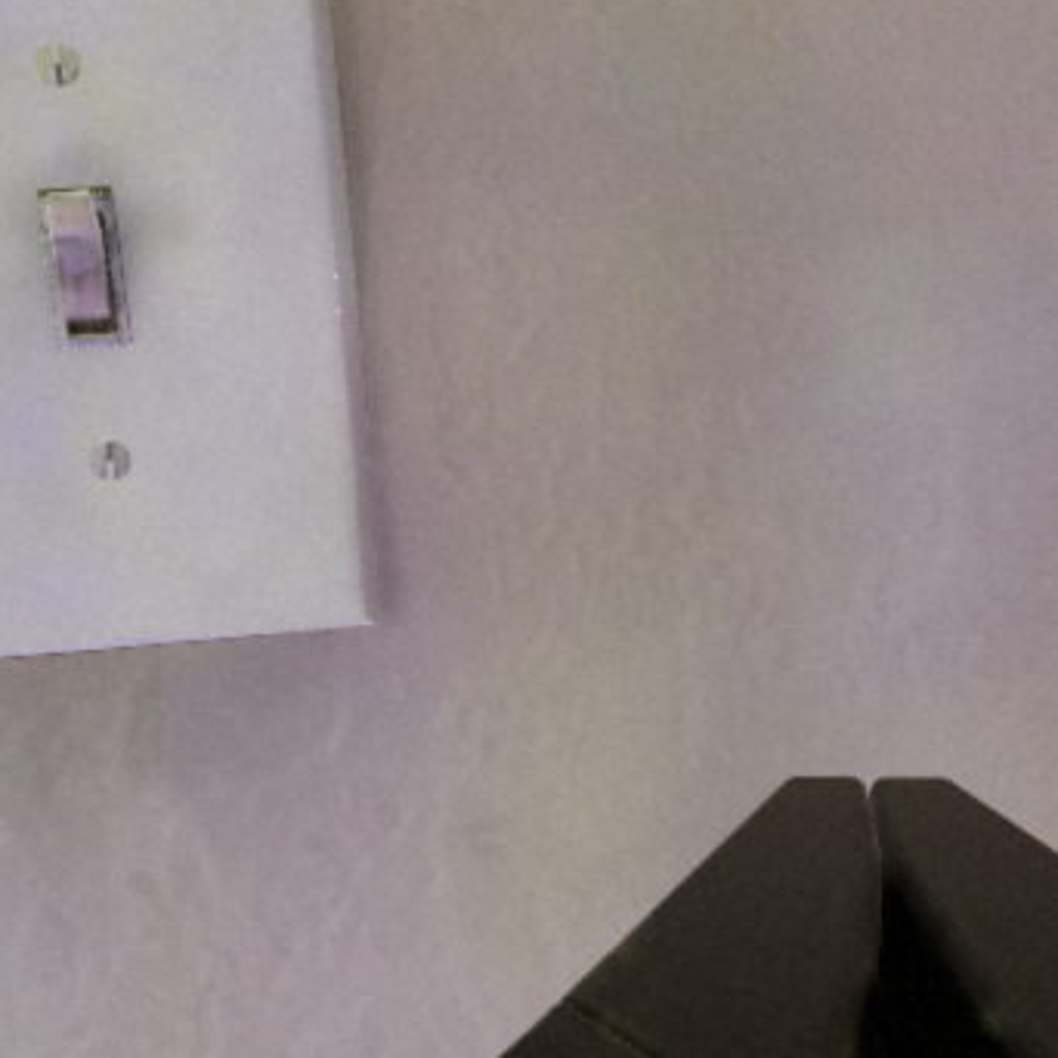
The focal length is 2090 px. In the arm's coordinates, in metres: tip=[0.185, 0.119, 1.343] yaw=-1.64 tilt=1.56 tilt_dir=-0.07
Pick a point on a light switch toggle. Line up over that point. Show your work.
Light switch toggle: pixel (78, 264)
Where the gripper would land: below the picture
Offset right in the picture: about -0.104 m
Offset up in the picture: about 0.210 m
Picture right, in the arm's axes = (cos(yaw), sin(yaw)) = (cos(-1.64), sin(-1.64)) = (-0.069, -0.998)
Picture up, in the arm's axes = (-sin(yaw), cos(yaw)) = (0.998, -0.069)
Move = offset right * picture right + offset up * picture up = -0.104 * (-0.069, -0.998) + 0.210 * (0.998, -0.069) = (0.217, 0.089) m
New position = tip + move = (0.185, 0.119) + (0.217, 0.089) = (0.402, 0.208) m
Length of the move = sqrt(0.217^2 + 0.089^2) = 0.235 m
Lined up to begin with (within 0.02 m)? 0.235 >= 0.02, so no
